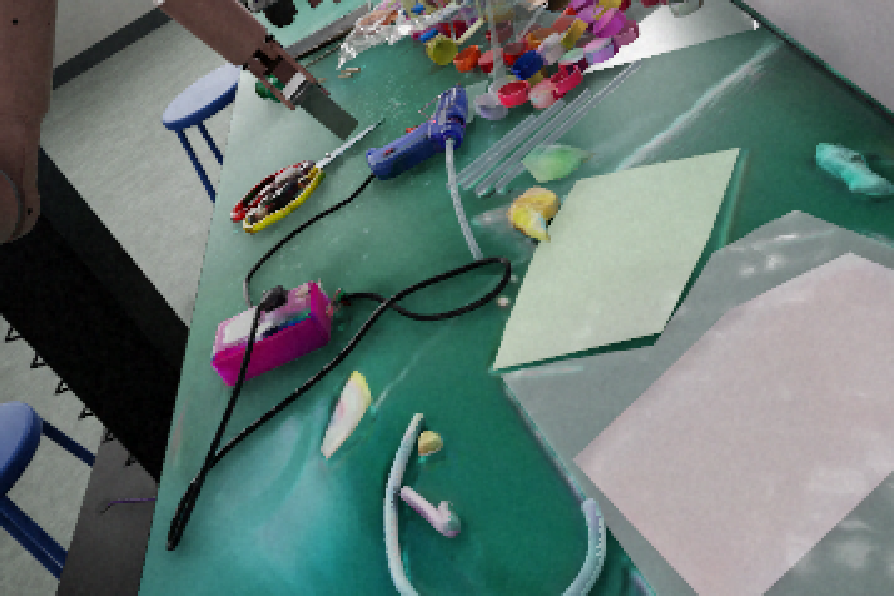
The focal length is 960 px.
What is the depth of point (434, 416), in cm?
64.9
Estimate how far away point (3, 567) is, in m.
2.210
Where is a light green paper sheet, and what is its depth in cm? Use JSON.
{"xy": [619, 294], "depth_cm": 64.6}
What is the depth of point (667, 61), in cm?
87.2
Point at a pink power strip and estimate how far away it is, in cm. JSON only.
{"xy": [291, 336], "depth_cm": 77.6}
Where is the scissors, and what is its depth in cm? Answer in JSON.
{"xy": [274, 199], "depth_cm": 104.6}
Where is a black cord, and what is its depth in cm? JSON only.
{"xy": [191, 494], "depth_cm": 68.4}
